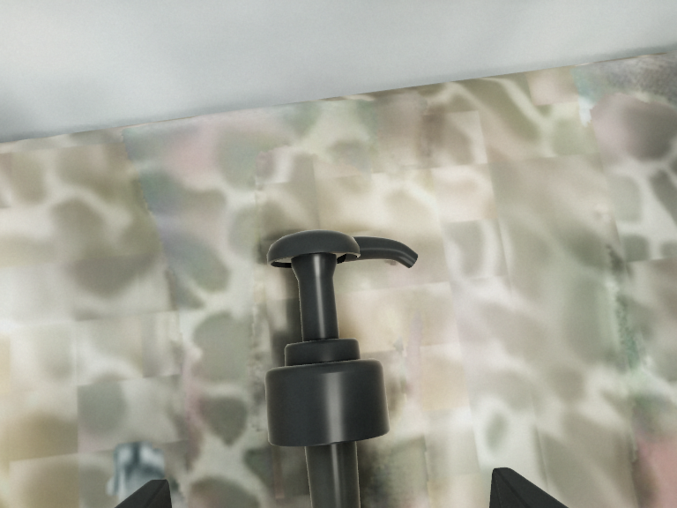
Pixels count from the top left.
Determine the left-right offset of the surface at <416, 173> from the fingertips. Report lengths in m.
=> right 0.028 m
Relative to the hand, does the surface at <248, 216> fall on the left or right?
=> left
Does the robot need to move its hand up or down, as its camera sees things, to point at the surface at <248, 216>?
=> up
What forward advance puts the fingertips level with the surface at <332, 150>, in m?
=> about 0.112 m
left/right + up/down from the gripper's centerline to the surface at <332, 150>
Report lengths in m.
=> right 0.002 m, up 0.038 m
